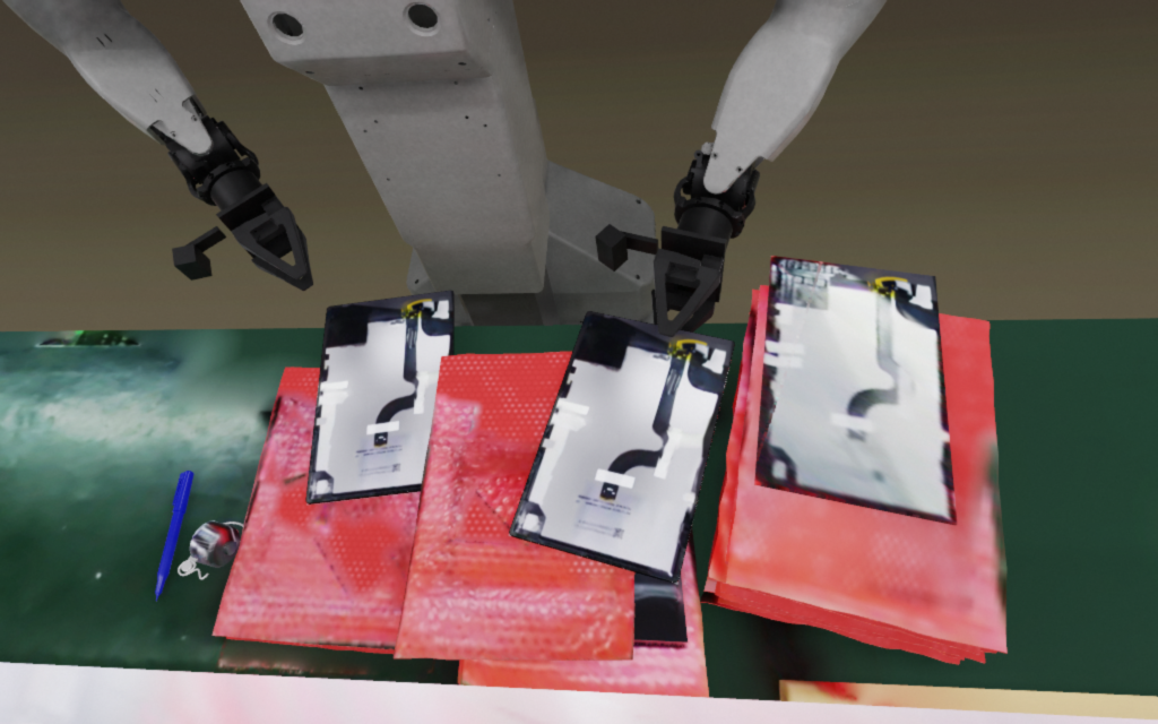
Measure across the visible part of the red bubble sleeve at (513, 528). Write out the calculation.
True size ~ 28.7 cm
Endpoints: (513, 354), (513, 660)
Size in the image = 660 - 354 = 306 px
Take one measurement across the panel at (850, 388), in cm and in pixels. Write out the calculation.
True size ~ 15.6 cm
Endpoints: (762, 382), (946, 396)
Size in the image = sqrt((946 - 762)**2 + (396 - 382)**2) = 185 px
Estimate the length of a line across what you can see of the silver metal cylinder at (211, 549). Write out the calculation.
True size ~ 4.5 cm
Endpoints: (191, 540), (231, 559)
Size in the image = sqrt((231 - 191)**2 + (559 - 540)**2) = 44 px
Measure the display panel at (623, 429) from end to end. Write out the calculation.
True size ~ 23.9 cm
Endpoints: (593, 559), (649, 323)
Size in the image = sqrt((649 - 593)**2 + (559 - 323)**2) = 243 px
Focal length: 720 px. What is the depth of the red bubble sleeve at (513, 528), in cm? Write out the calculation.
Distance = focal length * true size / size in the image = 720 * 28.7 / 306 = 67.5 cm
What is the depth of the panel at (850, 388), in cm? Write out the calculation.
Distance = focal length * true size / size in the image = 720 * 15.6 / 185 = 60.7 cm
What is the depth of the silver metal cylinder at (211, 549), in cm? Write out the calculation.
Distance = focal length * true size / size in the image = 720 * 4.5 / 44 = 73.6 cm
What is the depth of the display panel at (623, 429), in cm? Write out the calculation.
Distance = focal length * true size / size in the image = 720 * 23.9 / 243 = 70.8 cm
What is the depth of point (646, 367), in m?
0.701
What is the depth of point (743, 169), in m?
0.751
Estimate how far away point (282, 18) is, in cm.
65.6
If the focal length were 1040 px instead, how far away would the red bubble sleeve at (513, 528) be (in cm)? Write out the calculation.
Distance = focal length * true size / size in the image = 1040 * 28.7 / 306 = 97.5 cm
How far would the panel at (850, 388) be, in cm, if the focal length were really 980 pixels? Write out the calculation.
Distance = focal length * true size / size in the image = 980 * 15.6 / 185 = 82.6 cm
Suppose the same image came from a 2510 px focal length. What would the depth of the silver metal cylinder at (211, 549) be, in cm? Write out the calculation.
Distance = focal length * true size / size in the image = 2510 * 4.5 / 44 = 256.7 cm
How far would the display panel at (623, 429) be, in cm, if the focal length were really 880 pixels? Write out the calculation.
Distance = focal length * true size / size in the image = 880 * 23.9 / 243 = 86.6 cm
